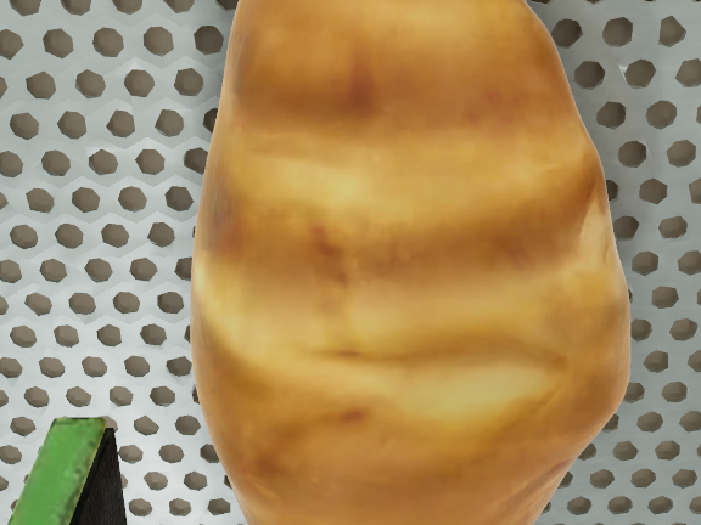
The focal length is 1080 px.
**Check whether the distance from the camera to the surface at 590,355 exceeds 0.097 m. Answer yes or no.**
Yes

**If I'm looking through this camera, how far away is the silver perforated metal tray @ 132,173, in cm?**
18.6 cm or so.

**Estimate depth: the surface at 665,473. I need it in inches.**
Looks like 8.4 in.

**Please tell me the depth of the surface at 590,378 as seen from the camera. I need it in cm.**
Close to 15.6 cm.

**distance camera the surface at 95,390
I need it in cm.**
It's roughly 20.9 cm from the lens.

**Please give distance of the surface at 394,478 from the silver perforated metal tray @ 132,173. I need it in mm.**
Looks like 70 mm.

